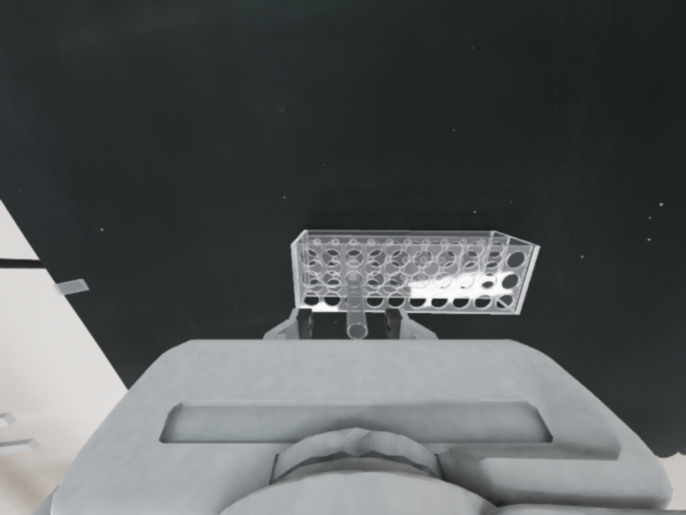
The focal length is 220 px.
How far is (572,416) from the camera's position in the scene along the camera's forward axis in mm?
82

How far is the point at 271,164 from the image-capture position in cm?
27.4

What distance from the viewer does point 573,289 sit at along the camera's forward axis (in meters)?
0.319

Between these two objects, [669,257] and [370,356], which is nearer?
[370,356]

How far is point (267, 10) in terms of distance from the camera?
0.743 ft

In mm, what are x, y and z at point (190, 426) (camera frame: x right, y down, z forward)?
(-57, 64, 84)

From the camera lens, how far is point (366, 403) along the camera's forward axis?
0.092 m

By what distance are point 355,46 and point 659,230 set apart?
1.447 feet

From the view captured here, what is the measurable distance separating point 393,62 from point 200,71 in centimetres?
21.0

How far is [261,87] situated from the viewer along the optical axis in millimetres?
248

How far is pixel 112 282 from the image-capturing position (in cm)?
33.3

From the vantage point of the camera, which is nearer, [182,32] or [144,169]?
[182,32]

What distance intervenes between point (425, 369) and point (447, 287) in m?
0.158

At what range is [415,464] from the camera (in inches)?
2.52

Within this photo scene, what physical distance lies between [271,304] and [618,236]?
0.481 meters

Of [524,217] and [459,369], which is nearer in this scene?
[459,369]

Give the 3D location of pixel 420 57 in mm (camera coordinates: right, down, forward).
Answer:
(82, -211, 236)
